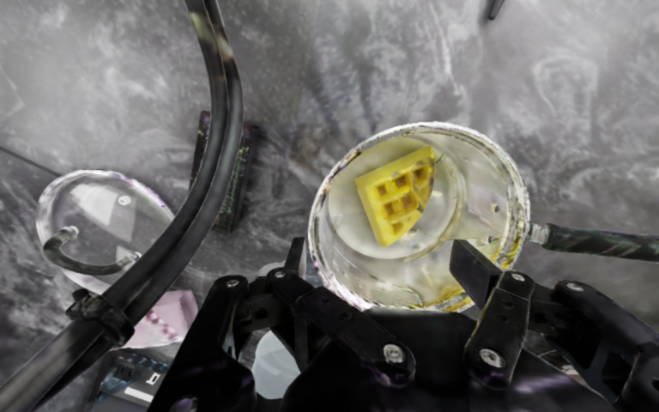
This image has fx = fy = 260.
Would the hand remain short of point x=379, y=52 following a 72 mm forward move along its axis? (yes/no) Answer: Yes
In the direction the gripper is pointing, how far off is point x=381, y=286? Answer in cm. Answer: 8.3 cm
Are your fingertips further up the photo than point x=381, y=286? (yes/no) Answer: Yes
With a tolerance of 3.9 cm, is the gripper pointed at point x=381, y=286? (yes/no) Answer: No
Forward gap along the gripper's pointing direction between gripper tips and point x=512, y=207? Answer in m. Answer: 0.050 m
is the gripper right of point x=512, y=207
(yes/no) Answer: No
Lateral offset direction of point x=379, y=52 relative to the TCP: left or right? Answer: Right
